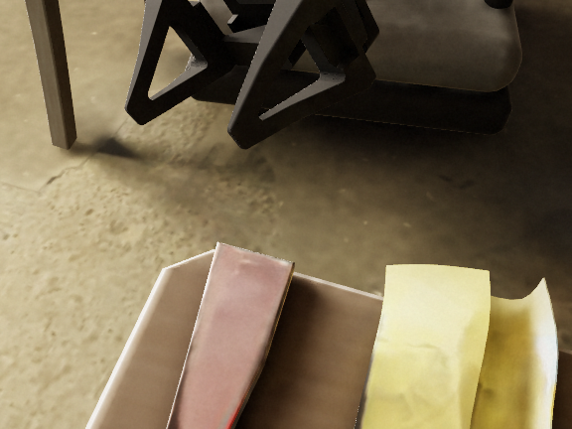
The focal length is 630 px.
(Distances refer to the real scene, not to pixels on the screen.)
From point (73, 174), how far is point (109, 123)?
0.119 m

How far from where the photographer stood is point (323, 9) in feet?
0.925

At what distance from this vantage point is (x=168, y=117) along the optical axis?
103.7 cm

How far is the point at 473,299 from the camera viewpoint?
0.873 feet

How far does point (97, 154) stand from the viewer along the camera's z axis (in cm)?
98.1

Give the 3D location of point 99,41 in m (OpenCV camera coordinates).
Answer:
(-0.344, -0.320, 1.158)

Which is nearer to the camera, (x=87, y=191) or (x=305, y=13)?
(x=305, y=13)

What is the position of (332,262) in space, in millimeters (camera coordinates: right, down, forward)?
(63, 66, 868)

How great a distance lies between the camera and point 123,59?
1128 millimetres

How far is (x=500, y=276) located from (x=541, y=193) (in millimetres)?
180

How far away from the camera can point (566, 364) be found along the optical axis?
27.2 centimetres

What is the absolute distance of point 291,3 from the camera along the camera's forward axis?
0.279 m

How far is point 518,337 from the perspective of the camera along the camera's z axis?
0.884 ft

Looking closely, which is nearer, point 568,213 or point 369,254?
point 369,254

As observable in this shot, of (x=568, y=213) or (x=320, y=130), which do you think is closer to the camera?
(x=568, y=213)

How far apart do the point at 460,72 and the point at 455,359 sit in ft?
2.305

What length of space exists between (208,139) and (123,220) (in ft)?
0.658
